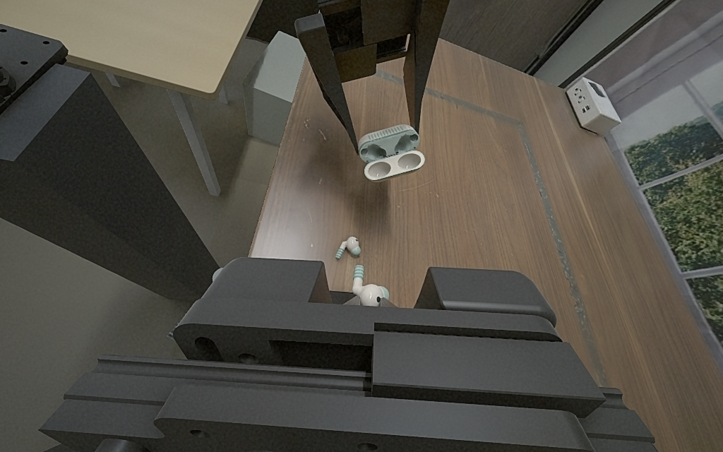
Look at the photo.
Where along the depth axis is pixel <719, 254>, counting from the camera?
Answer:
441 mm or so.
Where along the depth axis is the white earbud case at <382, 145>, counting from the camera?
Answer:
250 mm or so.
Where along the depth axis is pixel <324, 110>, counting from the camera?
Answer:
400 mm or so.
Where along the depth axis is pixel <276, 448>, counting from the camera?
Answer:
32 mm or so.
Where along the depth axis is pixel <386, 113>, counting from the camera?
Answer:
440 mm or so.
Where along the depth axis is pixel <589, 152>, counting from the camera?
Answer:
593 mm or so.
